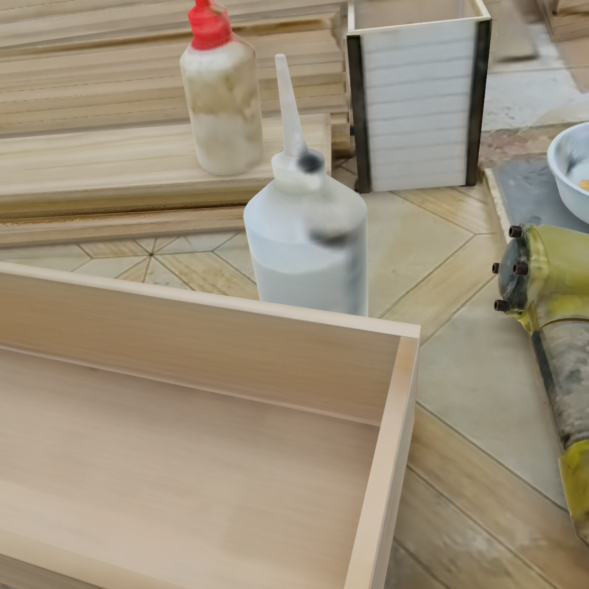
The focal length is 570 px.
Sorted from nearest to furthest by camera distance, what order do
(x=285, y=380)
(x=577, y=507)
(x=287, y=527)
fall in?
(x=577, y=507), (x=287, y=527), (x=285, y=380)

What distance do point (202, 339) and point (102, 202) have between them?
20.9cm

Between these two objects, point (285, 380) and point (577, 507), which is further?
point (285, 380)

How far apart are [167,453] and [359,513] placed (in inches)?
5.08

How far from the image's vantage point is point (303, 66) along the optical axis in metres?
0.509

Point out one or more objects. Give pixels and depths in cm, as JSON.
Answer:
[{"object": "red nozzle glue bottle", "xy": [234, 96], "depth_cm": 42.5}, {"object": "white slatted box", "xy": [400, 63], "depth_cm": 44.8}]

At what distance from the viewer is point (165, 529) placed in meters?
0.336

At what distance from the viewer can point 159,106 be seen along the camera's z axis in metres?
0.542

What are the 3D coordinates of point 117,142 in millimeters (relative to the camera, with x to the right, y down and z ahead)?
(-164, -141, 529)

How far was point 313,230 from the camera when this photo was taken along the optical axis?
0.316m

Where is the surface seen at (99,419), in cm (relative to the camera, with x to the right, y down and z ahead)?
(-13.5, 8.6, 39.4)

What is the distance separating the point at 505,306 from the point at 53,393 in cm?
32.4

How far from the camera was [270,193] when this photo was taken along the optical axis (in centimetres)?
32.5

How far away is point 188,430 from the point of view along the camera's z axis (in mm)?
380

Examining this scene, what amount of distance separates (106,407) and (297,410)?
0.135 m

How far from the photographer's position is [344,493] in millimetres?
338

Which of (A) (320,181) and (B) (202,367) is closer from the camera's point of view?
(A) (320,181)

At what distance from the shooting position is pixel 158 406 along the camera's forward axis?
0.395 meters
